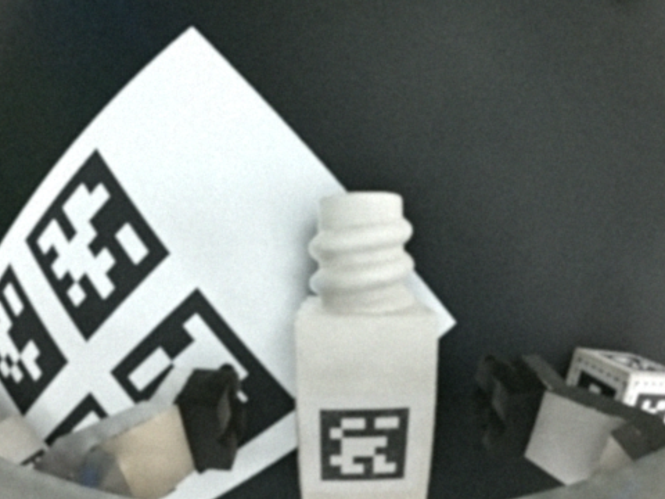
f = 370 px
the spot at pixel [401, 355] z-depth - 0.074 m
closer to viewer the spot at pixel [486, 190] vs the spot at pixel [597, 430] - the spot at pixel [597, 430]
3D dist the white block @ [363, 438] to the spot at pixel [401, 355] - 0.021 m
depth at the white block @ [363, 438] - 0.074 m
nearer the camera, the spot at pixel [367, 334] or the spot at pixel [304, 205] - the spot at pixel [367, 334]
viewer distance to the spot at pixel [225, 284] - 0.105 m
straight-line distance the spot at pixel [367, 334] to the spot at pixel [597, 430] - 0.050 m
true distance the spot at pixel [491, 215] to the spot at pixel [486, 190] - 0.007 m
